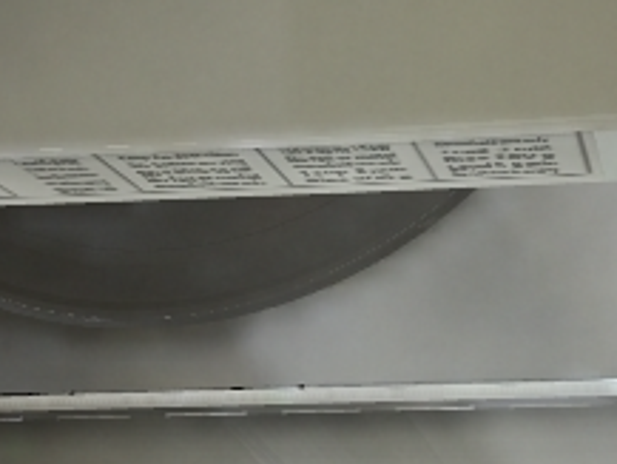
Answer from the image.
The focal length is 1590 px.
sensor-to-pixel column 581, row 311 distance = 46.8 cm
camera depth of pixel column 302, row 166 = 24.8 cm
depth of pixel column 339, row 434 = 53.2 cm
